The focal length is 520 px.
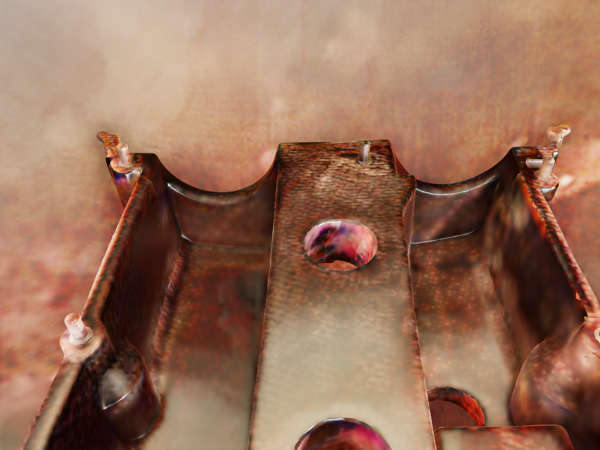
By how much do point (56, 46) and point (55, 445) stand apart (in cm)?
20.1

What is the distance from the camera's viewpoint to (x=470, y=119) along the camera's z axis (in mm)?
302

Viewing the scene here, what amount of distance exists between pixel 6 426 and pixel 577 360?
25.2 centimetres

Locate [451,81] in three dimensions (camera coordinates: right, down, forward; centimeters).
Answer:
(8.6, -8.2, 29.9)

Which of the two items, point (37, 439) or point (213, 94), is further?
point (213, 94)

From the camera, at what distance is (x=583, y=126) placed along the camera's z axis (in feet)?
0.906

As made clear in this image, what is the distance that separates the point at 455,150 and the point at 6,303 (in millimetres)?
258

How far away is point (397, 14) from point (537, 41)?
0.248 ft

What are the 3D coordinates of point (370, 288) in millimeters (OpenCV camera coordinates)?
(26, 23, 192)

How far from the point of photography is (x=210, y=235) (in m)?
0.288

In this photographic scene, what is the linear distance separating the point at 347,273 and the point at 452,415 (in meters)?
0.143

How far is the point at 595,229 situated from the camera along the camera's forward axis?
0.277 m

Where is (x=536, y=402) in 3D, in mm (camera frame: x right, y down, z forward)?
(85, 64, 189)

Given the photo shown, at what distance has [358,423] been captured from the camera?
15.6cm

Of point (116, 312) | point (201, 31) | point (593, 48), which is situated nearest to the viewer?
point (116, 312)

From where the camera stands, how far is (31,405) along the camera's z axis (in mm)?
262

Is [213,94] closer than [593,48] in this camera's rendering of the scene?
No

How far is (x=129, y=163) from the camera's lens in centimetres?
25.3

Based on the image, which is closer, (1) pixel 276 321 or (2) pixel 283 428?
(2) pixel 283 428

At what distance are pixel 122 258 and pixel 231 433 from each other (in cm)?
8.3

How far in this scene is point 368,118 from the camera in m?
0.315

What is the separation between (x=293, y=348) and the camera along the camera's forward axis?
0.174m

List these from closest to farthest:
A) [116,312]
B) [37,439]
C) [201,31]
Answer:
1. [37,439]
2. [116,312]
3. [201,31]
